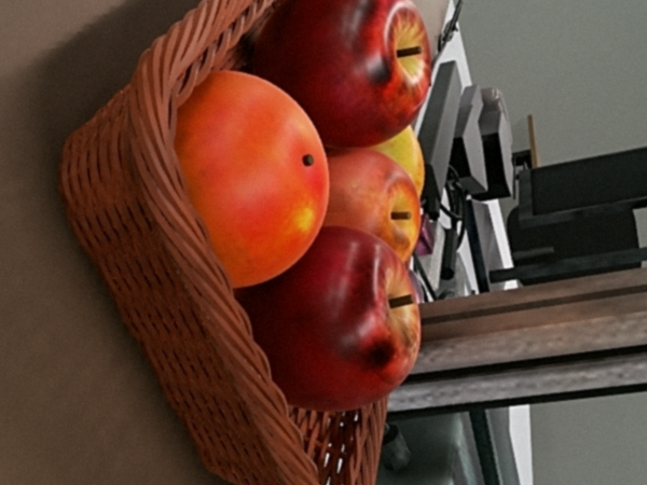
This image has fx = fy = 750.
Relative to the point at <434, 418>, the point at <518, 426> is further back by 77.4 centimetres.
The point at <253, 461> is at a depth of 25.0 centimetres.
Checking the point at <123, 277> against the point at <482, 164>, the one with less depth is the point at <123, 277>.
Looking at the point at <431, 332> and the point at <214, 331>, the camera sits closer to the point at <214, 331>.
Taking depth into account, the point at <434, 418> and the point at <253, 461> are 24.9 centimetres apart.
